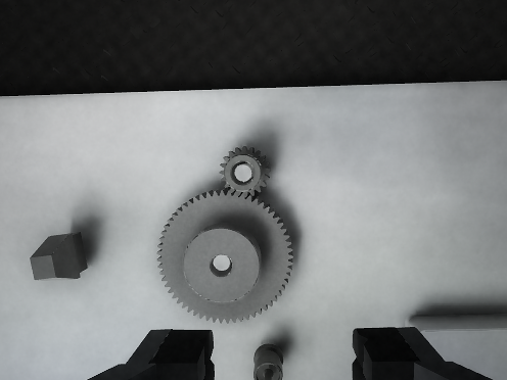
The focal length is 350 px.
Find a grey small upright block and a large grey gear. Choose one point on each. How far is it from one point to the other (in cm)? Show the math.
Grey small upright block: pixel (61, 250), depth ≈ 15.2 cm
Large grey gear: pixel (266, 256), depth ≈ 16.0 cm
Offset across the image ≈ 8.9 cm
Depth offset = 16.0 - 15.2 = 0.8 cm
Distance = √(offset across the image² + depth offset²) = √(8.9² + 0.8²) = 8.9 cm
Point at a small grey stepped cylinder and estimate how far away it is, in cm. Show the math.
Pixel: (273, 374)
Opposite edges: (254, 366), (282, 366)
Size in pixels = 282 - 254 = 28 px
Actual size ≈ 1.3 cm
Distance from the camera = focal length · actual size / size in pixels = 350 · 1.3 / 28 = 16.2 cm
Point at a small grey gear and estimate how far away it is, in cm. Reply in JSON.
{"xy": [246, 188], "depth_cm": 14.6}
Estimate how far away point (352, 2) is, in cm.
16.4
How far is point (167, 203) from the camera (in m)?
0.168
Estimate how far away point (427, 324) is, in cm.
16.4
